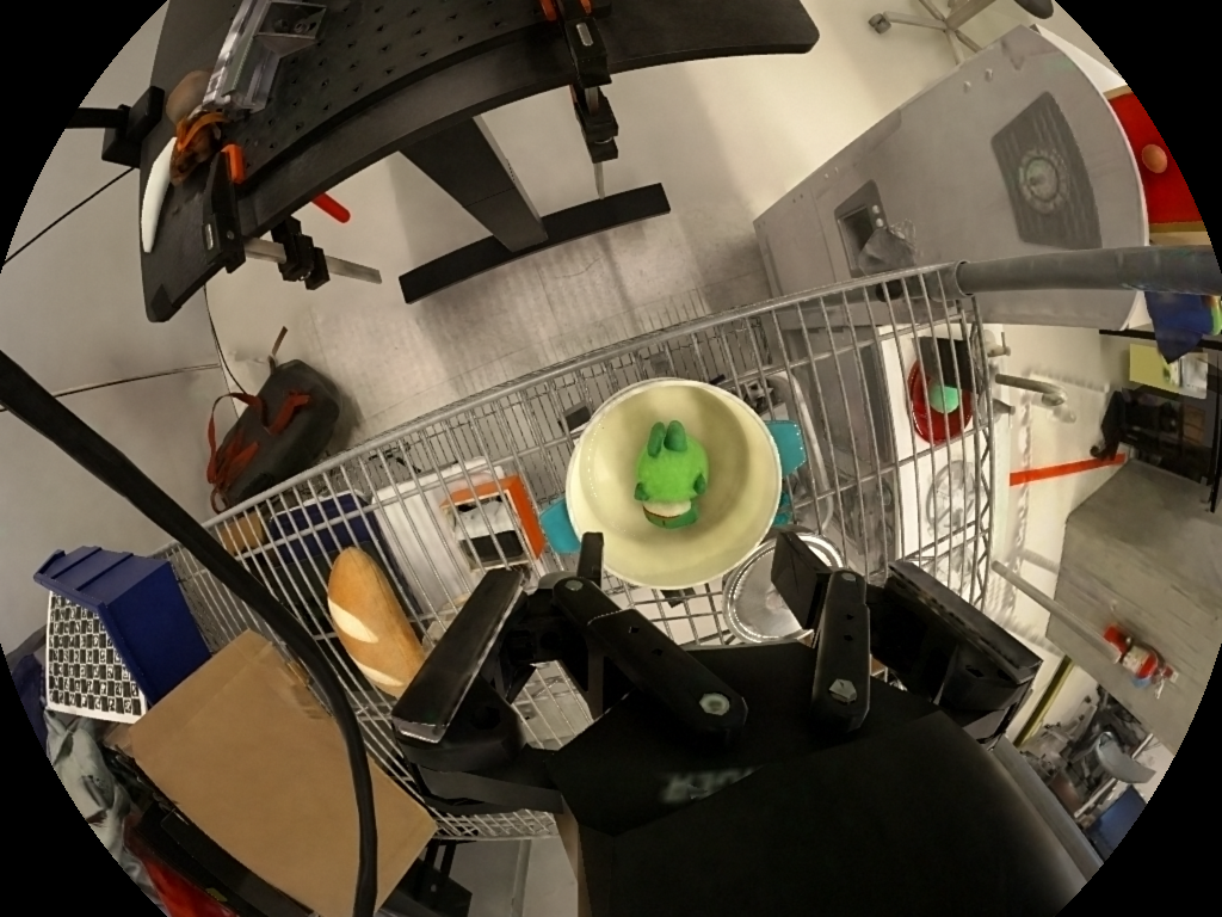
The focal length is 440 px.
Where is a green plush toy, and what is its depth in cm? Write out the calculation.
Pixel: (682, 466)
Edges: (633, 474), (708, 474)
Apparent size = 708 - 633 = 75 px
Real size ≈ 4.7 cm
Distance from the camera = focal length · real size / apparent size = 440 · 4.7 / 75 = 27.6 cm
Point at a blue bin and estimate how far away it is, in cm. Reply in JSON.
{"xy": [172, 648], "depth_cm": 28.1}
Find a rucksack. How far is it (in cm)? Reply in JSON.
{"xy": [295, 412], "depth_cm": 81.3}
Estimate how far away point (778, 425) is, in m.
0.238
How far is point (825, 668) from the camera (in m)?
0.074
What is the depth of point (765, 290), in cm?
95.0
